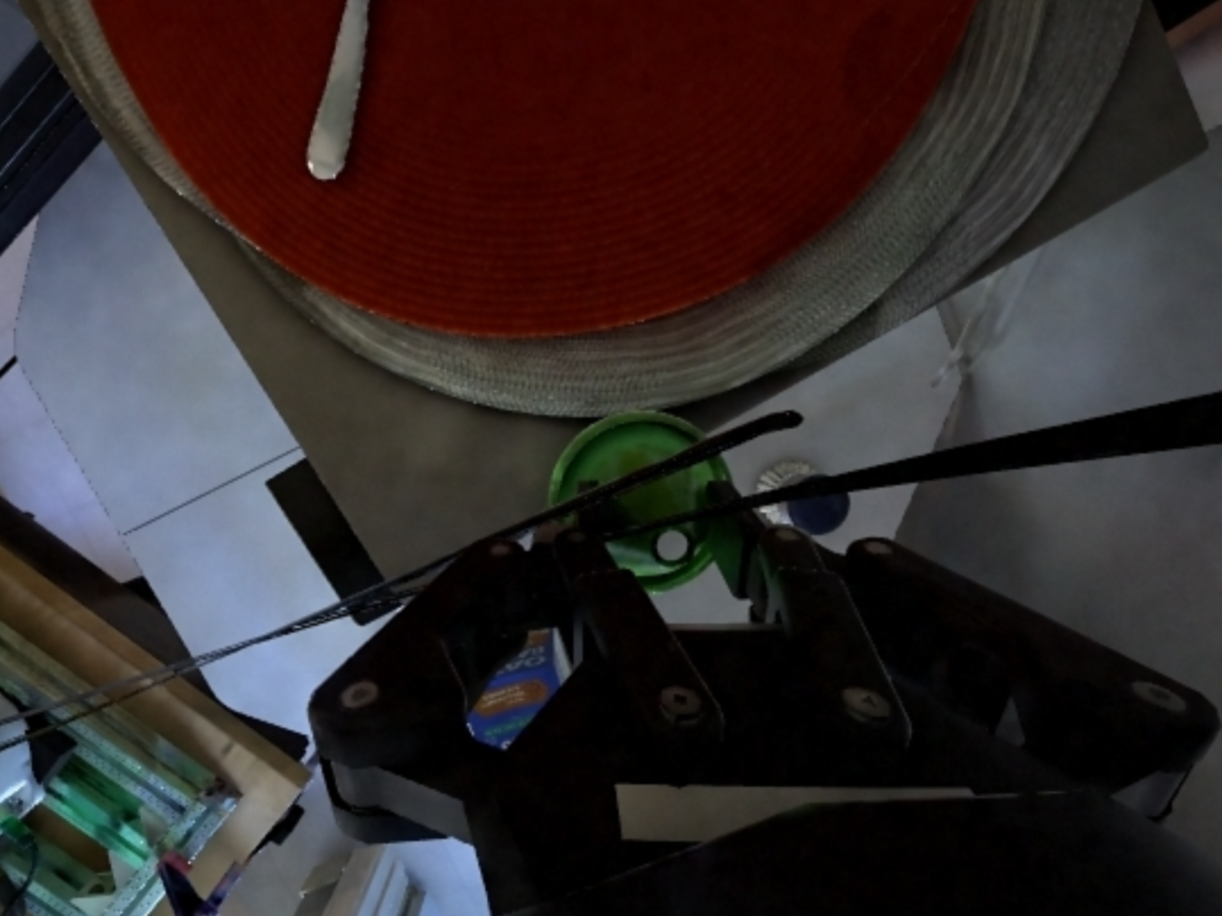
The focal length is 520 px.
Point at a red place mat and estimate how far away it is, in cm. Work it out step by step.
Position in the image: (871, 80)
Edges: (875, 9), (926, 48)
Size in the image = √((926 - 875)² + (48 - 9)²) = 64 px
Actual size ≈ 2.5 cm
Distance from the camera = focal length × actual size / size in the image = 520 × 2.5 / 64 = 20.3 cm
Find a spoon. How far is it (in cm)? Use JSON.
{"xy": [343, 114], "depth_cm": 21.3}
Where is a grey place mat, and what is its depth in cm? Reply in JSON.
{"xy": [1019, 175], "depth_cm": 22.9}
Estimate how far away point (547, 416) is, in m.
0.250
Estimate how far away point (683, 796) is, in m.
0.064
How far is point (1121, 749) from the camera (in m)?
0.075
